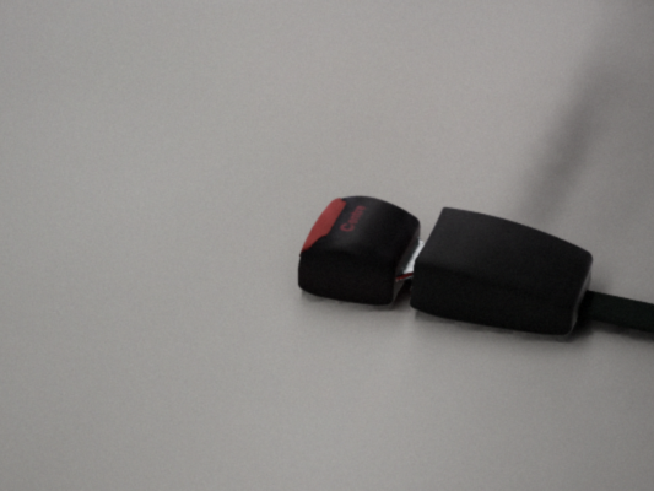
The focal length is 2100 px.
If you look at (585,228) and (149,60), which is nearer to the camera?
(585,228)

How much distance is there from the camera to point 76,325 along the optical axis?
0.956 meters

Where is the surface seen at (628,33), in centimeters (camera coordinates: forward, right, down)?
(118.6, 17.0, -12.0)

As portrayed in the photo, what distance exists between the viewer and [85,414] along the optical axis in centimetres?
90.3

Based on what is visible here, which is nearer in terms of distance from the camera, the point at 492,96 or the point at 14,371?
the point at 14,371

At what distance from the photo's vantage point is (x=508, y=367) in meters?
0.931

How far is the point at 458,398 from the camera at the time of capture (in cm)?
91.2

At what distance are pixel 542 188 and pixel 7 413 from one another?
1.000ft

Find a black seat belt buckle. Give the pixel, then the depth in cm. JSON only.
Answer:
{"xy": [454, 275], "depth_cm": 94.1}

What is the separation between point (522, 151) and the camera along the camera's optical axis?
3.548 ft

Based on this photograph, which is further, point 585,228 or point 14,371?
point 585,228

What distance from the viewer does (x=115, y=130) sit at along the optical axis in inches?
43.25

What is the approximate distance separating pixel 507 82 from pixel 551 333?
0.769ft

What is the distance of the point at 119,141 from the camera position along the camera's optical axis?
1089mm

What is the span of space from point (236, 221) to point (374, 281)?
0.100 m

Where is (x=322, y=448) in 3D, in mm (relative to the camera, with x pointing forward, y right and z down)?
(884, -2, 86)

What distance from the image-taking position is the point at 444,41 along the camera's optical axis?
3.868 feet

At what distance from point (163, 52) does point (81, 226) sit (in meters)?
0.178
